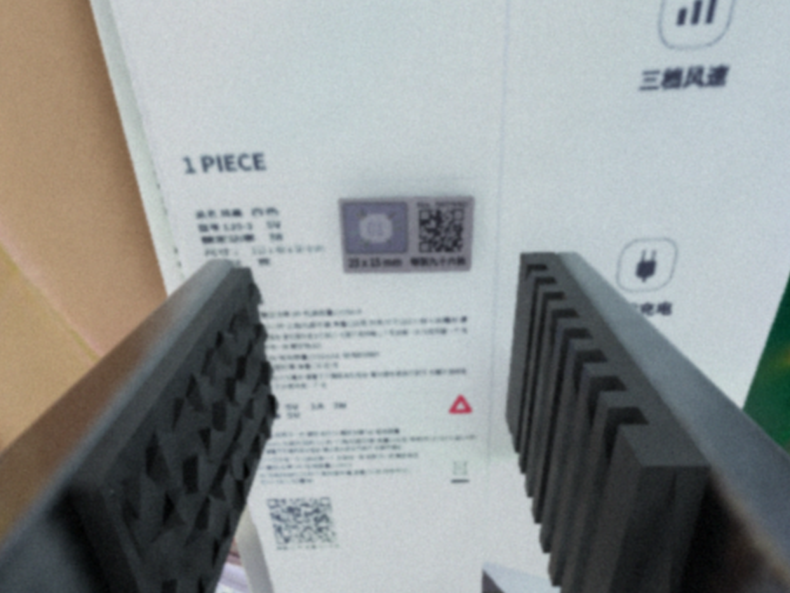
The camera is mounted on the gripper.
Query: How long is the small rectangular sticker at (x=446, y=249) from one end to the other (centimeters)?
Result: 2.5cm
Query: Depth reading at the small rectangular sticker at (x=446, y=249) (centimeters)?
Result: 10.5cm
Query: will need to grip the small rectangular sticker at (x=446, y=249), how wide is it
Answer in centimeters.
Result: 1.5cm
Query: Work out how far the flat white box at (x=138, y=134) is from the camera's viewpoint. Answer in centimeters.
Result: 10.6cm
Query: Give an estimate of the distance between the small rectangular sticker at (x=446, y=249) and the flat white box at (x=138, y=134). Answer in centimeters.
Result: 6.4cm
